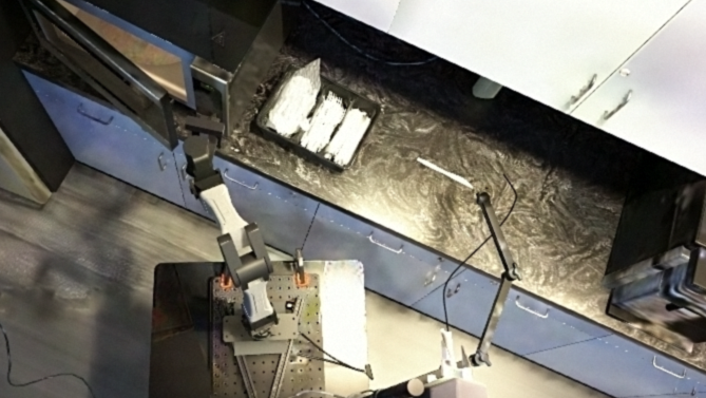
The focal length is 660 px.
[INFO] closer to viewer the counter door @ <156, 167> vs the black tray @ <355, 97>: The black tray.
[INFO] the point at <436, 263>/the point at <192, 318> farther from lens: The point at <436, 263>.
[INFO] the point at <548, 3> depth estimate: 1.3 meters.
[INFO] the point at <293, 327> camera range: 1.8 meters.
